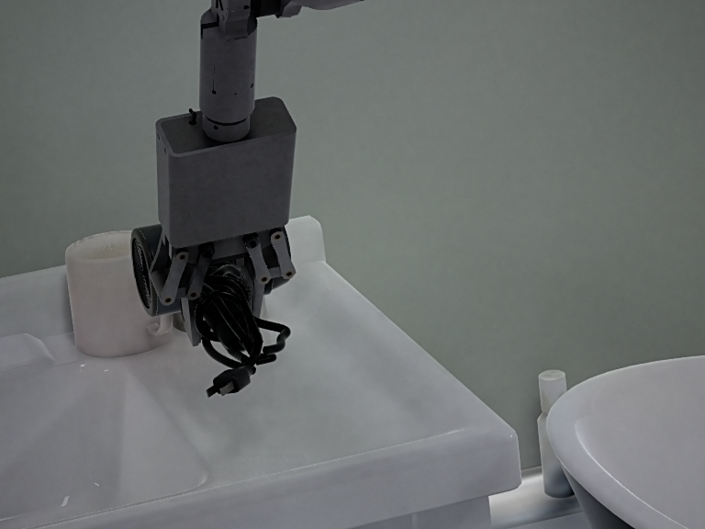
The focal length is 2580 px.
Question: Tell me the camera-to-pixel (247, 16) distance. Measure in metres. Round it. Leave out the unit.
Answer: 1.8

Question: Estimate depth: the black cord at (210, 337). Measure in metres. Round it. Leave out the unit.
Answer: 2.0

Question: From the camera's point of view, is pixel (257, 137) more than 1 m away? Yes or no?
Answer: yes

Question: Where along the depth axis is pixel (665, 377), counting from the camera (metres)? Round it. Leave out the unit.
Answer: 2.4

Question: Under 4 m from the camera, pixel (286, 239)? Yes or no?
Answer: yes

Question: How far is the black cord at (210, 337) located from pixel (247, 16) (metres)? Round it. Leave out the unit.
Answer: 0.3

